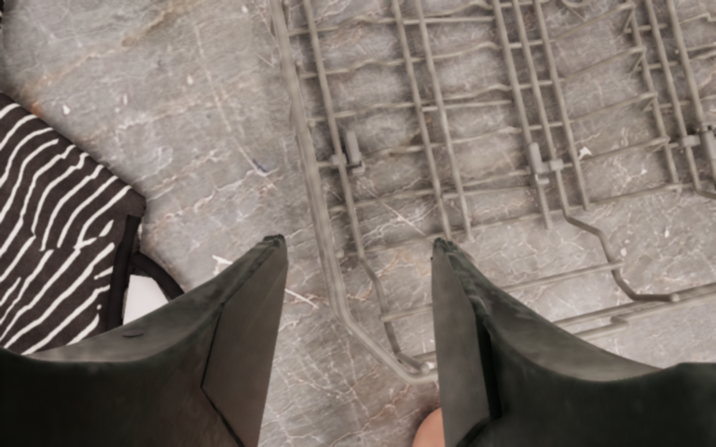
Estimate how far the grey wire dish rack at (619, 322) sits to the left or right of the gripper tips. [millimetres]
122 millimetres to the right
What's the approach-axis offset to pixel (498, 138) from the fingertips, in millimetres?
164 millimetres
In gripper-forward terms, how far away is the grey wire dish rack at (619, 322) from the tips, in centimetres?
1.9 centimetres
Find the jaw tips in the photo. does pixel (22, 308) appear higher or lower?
Lower
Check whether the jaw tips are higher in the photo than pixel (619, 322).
Yes
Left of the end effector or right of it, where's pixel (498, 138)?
Right
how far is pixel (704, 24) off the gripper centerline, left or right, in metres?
0.253 metres to the right
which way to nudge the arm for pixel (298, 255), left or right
Left
